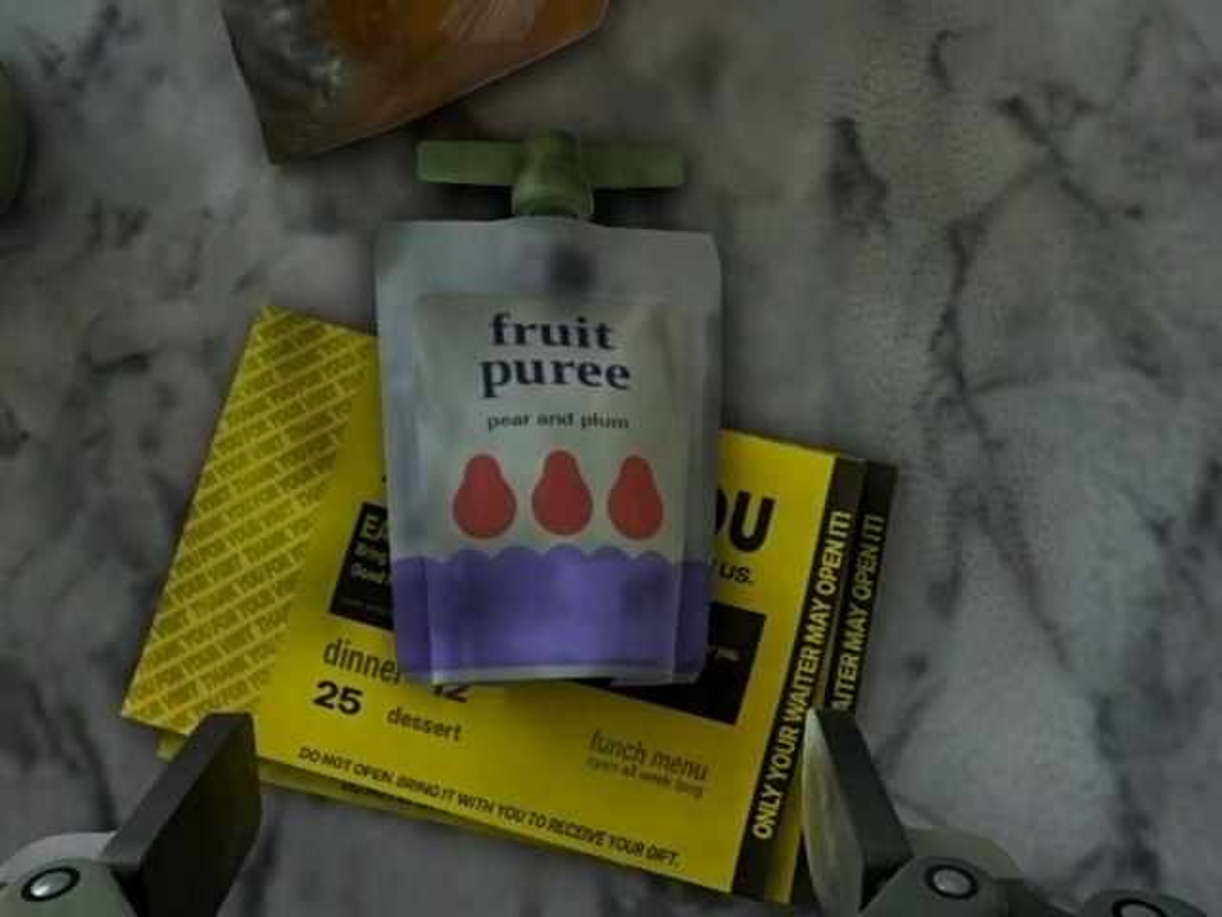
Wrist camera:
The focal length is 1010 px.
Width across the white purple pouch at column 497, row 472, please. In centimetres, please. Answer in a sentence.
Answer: Width-wise, the white purple pouch at column 497, row 472 comes in at 7.8cm.
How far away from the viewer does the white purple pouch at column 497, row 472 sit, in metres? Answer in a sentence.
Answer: The estimated depth of the white purple pouch at column 497, row 472 from the camera is 0.219m.
